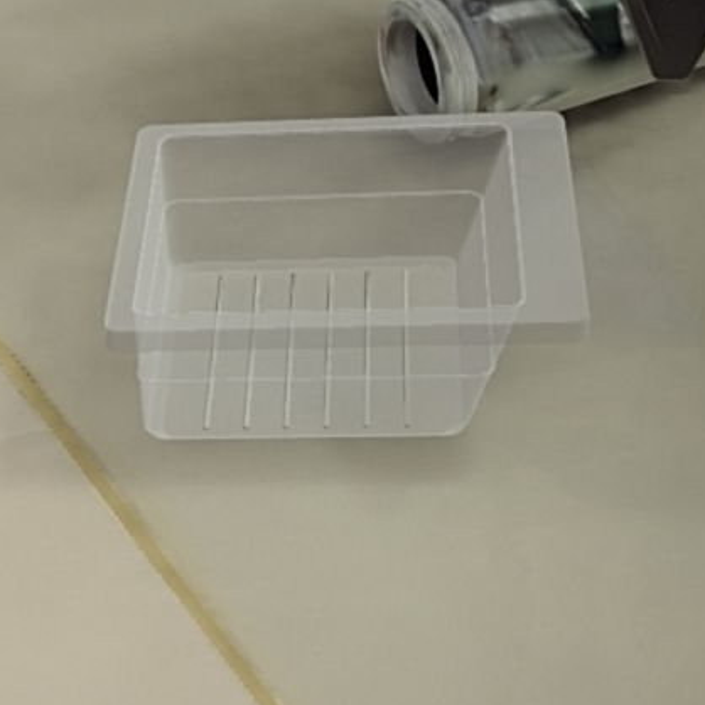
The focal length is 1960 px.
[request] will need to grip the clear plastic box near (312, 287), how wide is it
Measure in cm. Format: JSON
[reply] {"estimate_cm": 11.6}
